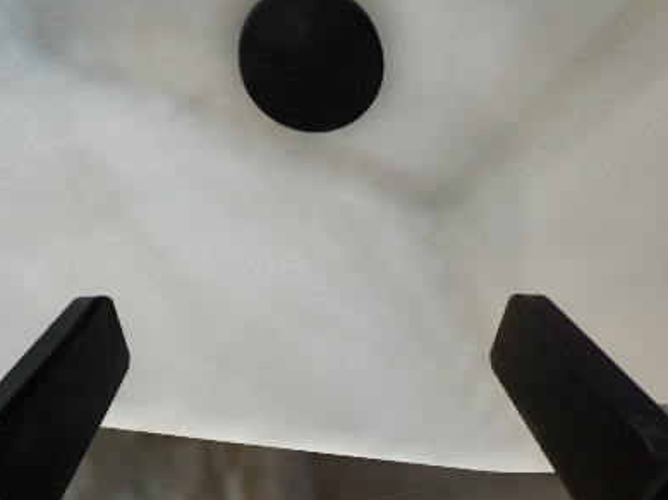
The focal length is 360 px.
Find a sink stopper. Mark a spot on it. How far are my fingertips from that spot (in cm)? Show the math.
Where the fingertips would meet: pixel (308, 293), depth ≈ 9.4 cm
Sink stopper: pixel (323, 36), depth ≈ 16.6 cm
Forward = object depth - fingertip depth = 16.6 - 9.4 = 7.2 cm
Right of the fingertips ≈ 0.9 cm
Down from the fingertips ≈ -10.8 cm
Total distance = √(forward² + right² + down²) = √(7.2² + 0.9² + (-10.8)²) = 13.0 cm
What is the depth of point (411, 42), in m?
0.19
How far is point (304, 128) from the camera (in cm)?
20.3
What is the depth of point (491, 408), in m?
0.19
